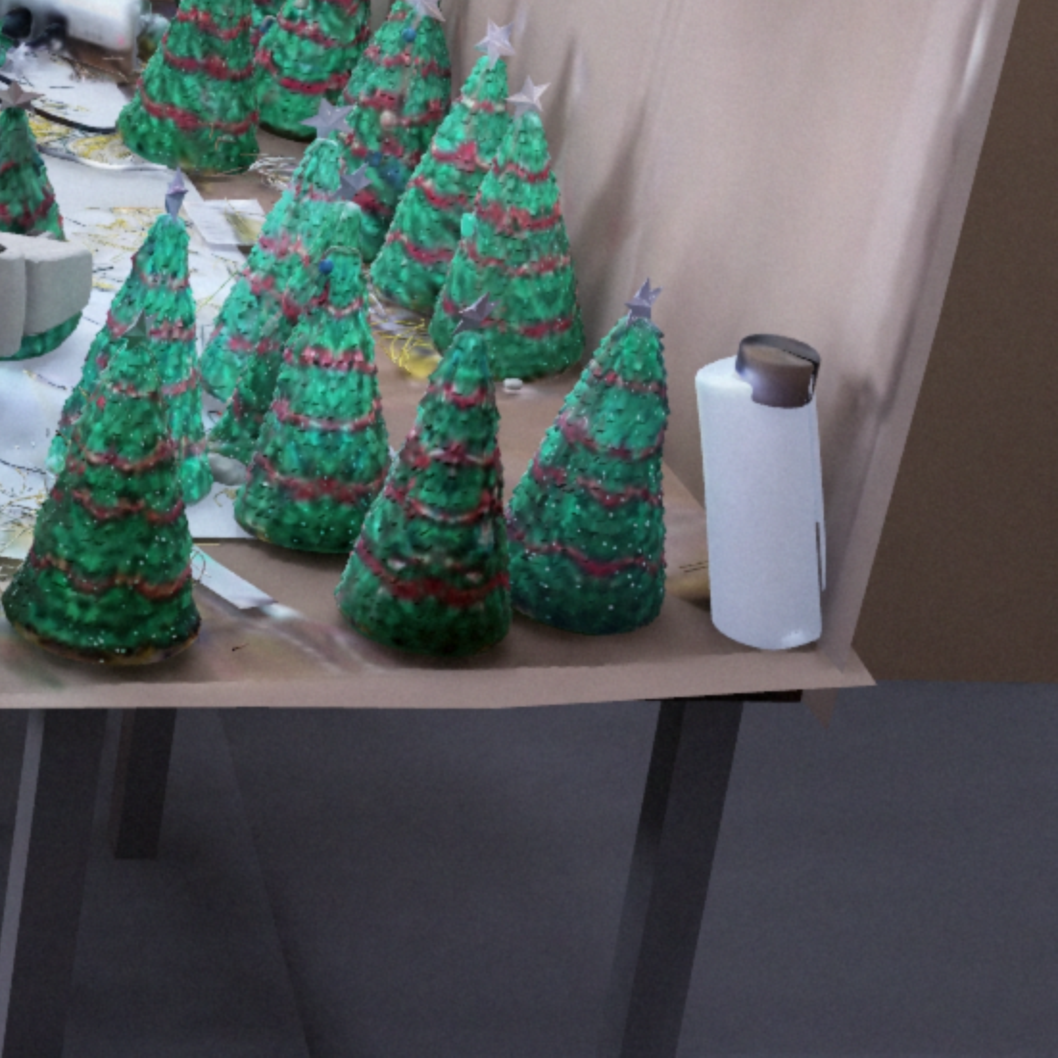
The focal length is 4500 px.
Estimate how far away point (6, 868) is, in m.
3.799
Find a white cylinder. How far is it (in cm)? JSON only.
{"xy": [769, 607], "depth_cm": 256.9}
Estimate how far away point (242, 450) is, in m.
2.728
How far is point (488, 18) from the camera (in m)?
2.994
